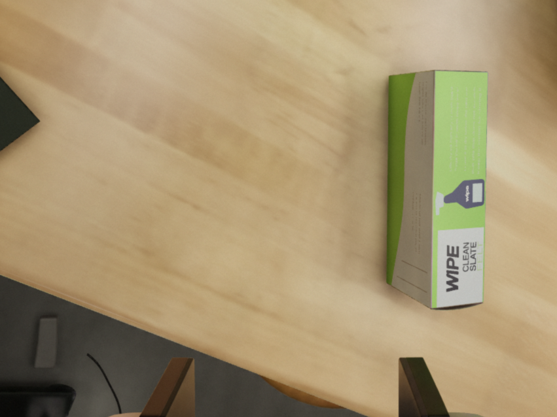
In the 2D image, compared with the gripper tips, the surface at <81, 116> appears higher.
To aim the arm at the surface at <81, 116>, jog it 0.115 m to the left and 0.085 m up.
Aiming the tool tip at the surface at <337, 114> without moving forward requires 0.020 m to the right and 0.087 m up.
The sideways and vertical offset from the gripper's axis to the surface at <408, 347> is 0.066 m to the right and 0.062 m down.
